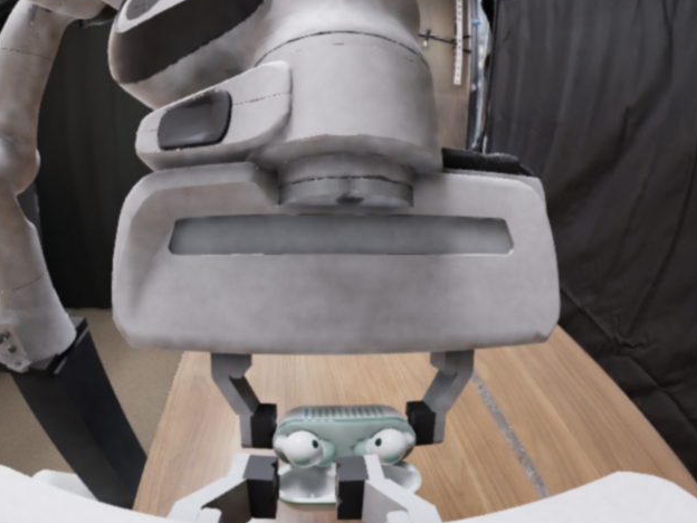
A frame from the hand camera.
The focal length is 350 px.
> What's the length of the vector from the spot at pixel [380, 369] to the spot at pixel [493, 59]?
a: 996 millimetres b: 1431 millimetres
a: 996 millimetres
> Could you work out the distance between the spot at pixel [593, 212] and the spot at pixel [200, 138]?
a: 743 millimetres b: 357 millimetres
a: 743 millimetres
> Q: distance between the spot at pixel [179, 28] and the spot at pixel [452, 505]?
a: 459 millimetres b: 914 millimetres c: 231 millimetres d: 1818 millimetres
a: 459 millimetres
